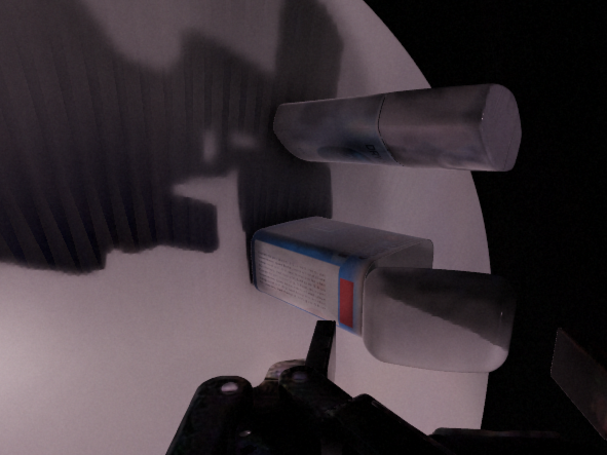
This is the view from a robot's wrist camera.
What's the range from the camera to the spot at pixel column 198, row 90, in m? 0.195m
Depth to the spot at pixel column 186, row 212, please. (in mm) 198mm
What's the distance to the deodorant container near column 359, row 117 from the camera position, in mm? 178mm
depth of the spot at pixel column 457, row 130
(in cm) 14.5cm
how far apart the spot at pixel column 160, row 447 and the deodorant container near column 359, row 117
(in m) 0.190m
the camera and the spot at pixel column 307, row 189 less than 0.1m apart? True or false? false
